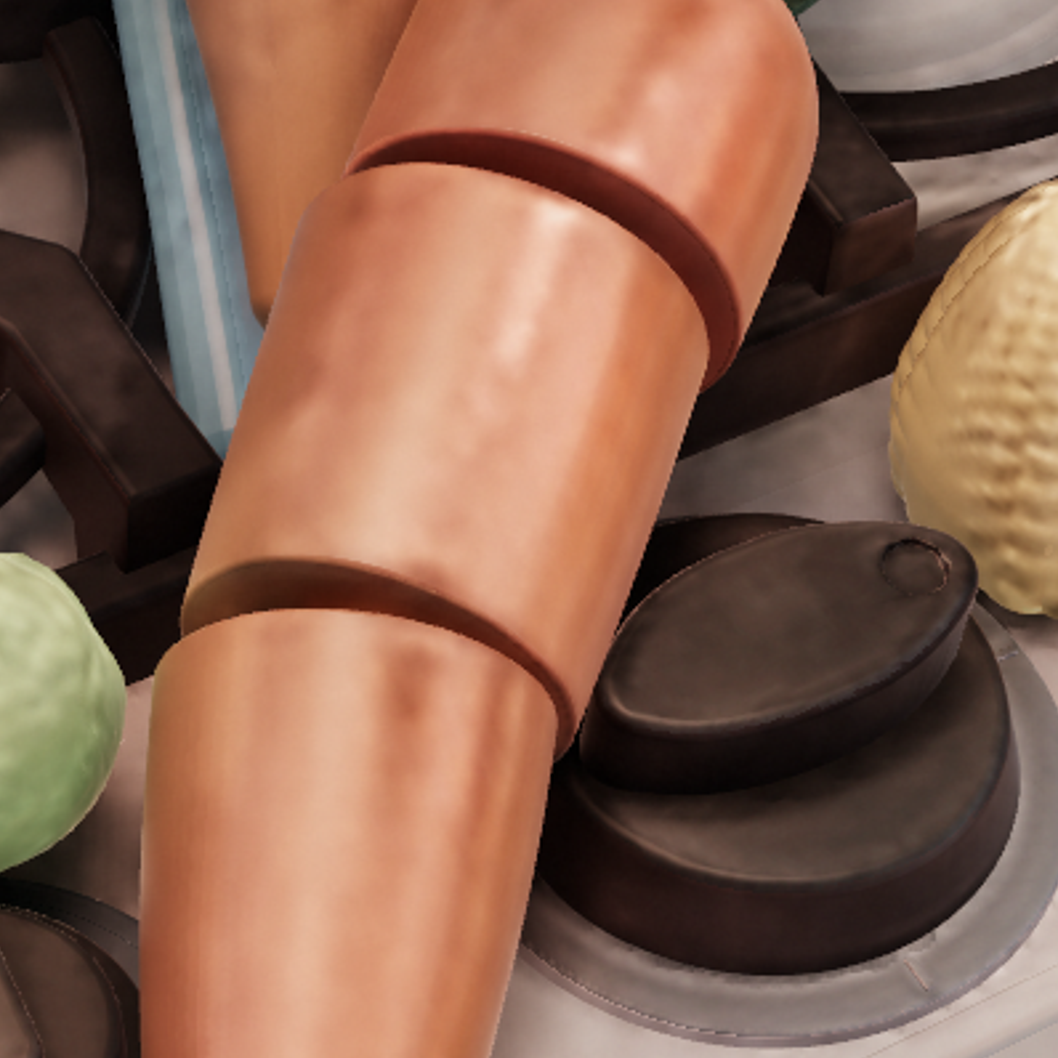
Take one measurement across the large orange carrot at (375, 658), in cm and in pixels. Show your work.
Physical span ≈ 3.4 cm
Opposite edges: (186, 593), (578, 728)
Span in pixels = √((578 − 186)² + (728 − 593)²) = 415 px
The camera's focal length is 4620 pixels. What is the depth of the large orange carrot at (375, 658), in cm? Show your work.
Distance = focal length × physical span / span in pixels = 4620 × 3.4 / 415 = 37.9 cm
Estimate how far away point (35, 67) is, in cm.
45.2
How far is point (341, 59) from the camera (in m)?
0.415
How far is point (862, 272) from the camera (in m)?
0.438
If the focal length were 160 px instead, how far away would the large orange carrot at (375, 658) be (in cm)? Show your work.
Distance = focal length × physical span / span in pixels = 160 × 3.4 / 415 = 1.3 cm
